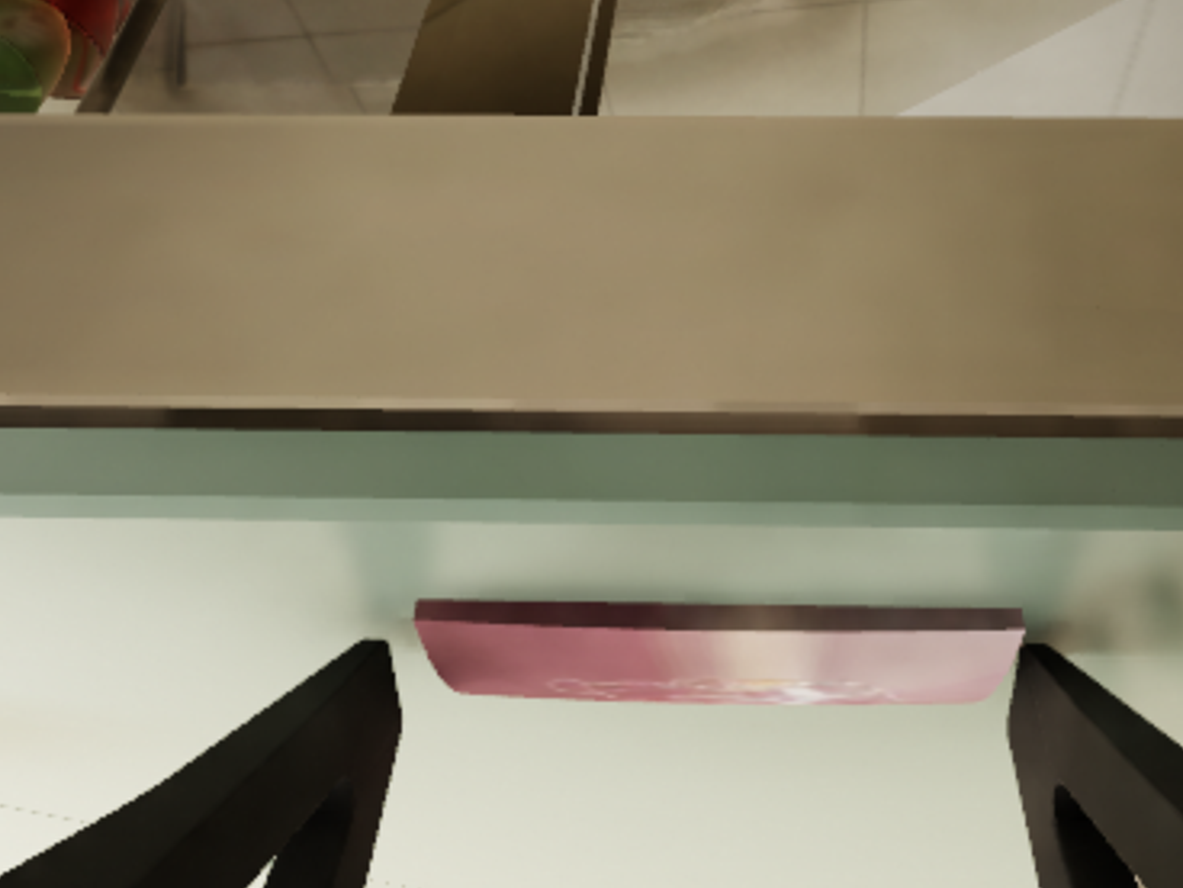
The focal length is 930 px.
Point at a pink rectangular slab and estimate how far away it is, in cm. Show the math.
Position in the image: (586, 638)
Opposite edges: (424, 649), (1015, 658)
Size in pixels = sqrt((1015 - 424)**2 + (658 - 649)**2) = 591 px
Actual size ~ 6.4 cm
Depth = focal length * actual size / size in pixels = 930 * 6.4 / 591 = 10.1 cm
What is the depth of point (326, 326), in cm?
9.3
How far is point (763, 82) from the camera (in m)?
1.085
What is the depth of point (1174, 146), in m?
0.105
